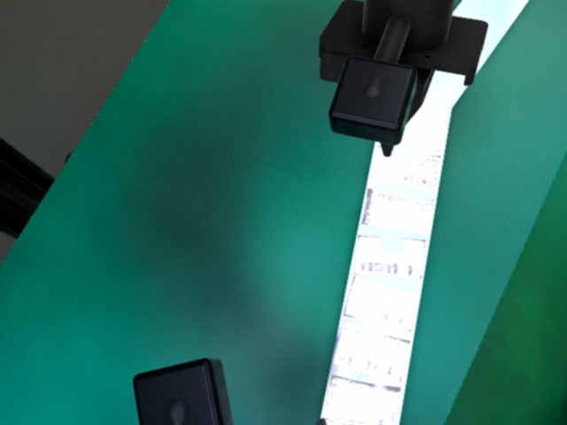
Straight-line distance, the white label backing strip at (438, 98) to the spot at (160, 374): 39.1 cm.
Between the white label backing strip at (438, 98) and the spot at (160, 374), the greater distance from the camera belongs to the white label backing strip at (438, 98).
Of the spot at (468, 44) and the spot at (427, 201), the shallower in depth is the spot at (468, 44).
